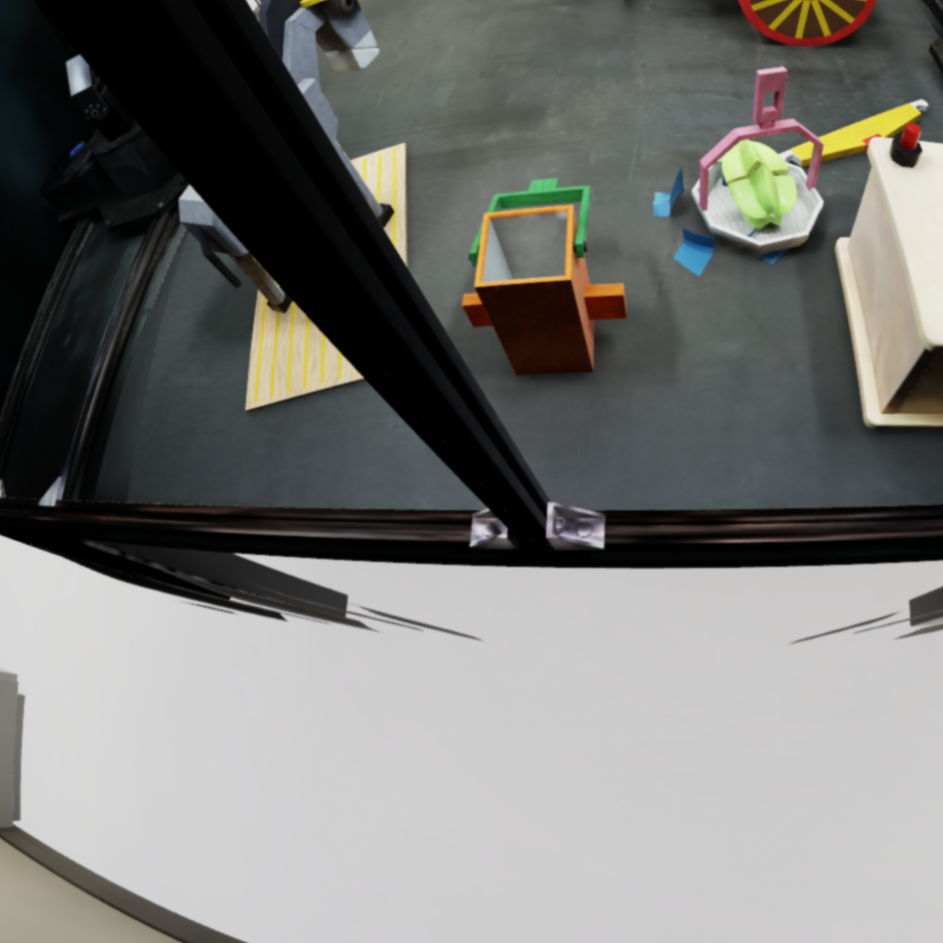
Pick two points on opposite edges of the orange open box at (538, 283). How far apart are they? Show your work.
Real size: about 12.5 cm
Edge pixels: (508, 192), (569, 373)
Size in the image = sqrt((569 - 508)^2 + (373 - 192)^2) = 191 px
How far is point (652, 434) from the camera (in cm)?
38.7
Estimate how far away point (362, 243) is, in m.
0.136
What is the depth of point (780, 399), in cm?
38.0
